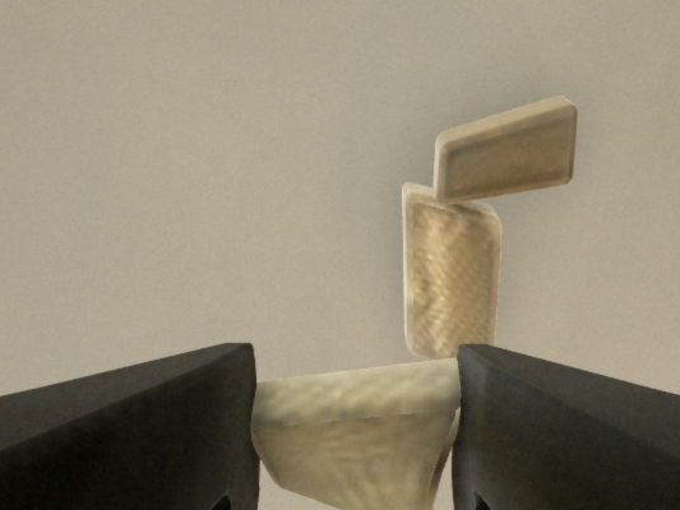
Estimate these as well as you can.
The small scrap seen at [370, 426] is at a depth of 6.8 cm.
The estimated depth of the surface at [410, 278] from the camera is 12.0 cm.
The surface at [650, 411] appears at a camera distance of 3.4 cm.
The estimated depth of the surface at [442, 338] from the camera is 12.4 cm.
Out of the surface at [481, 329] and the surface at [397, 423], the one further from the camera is the surface at [481, 329].
